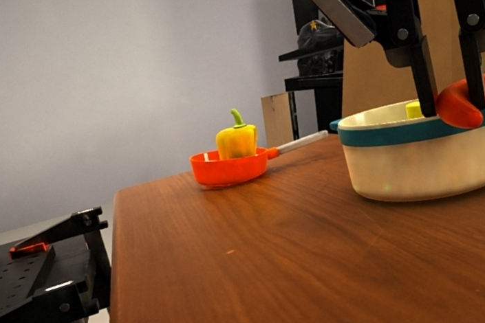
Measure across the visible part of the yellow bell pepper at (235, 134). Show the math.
Actual span ~ 4.3 cm
Opposite edges: (217, 134), (257, 134)
Span in pixels = 257 - 217 = 40 px
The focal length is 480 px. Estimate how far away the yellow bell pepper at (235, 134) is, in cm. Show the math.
Depth = focal length * actual span / span in pixels = 480 * 4.3 / 40 = 51.6 cm
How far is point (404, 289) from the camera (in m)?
0.209
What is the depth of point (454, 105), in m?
0.211
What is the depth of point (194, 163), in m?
0.514
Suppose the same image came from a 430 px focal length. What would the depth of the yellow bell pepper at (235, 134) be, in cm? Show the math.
Depth = focal length * actual span / span in pixels = 430 * 4.3 / 40 = 46.2 cm
